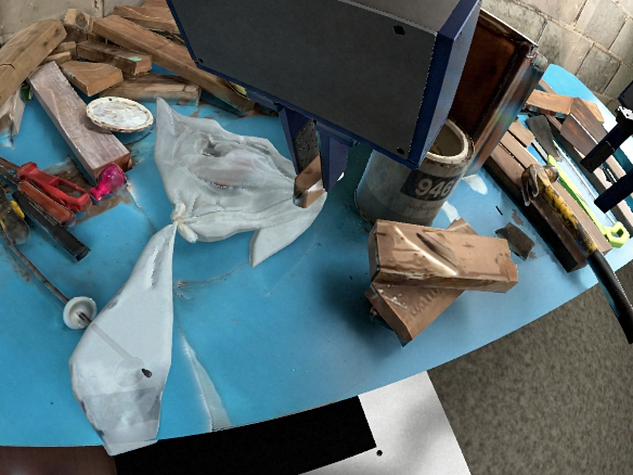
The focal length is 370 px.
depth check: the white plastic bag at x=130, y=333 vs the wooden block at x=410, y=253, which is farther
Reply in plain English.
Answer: Comparing how far the white plastic bag at x=130, y=333 and the wooden block at x=410, y=253 are from the camera, the farther is the wooden block.
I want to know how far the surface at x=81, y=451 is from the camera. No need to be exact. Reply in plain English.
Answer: The picture puts the surface at x=81, y=451 at a depth of 0.31 metres.
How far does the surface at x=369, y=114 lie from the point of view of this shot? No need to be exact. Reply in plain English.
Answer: The depth of the surface at x=369, y=114 is 0.16 metres.
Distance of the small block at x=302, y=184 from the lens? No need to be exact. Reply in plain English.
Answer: The small block at x=302, y=184 has a depth from the camera of 0.28 metres.
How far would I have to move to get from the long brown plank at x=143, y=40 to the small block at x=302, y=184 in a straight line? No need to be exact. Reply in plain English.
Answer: The straight-line distance between the long brown plank at x=143, y=40 and the small block at x=302, y=184 is 0.41 metres.
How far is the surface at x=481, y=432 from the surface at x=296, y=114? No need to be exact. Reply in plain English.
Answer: The surface at x=481, y=432 and the surface at x=296, y=114 are 1.23 metres apart.
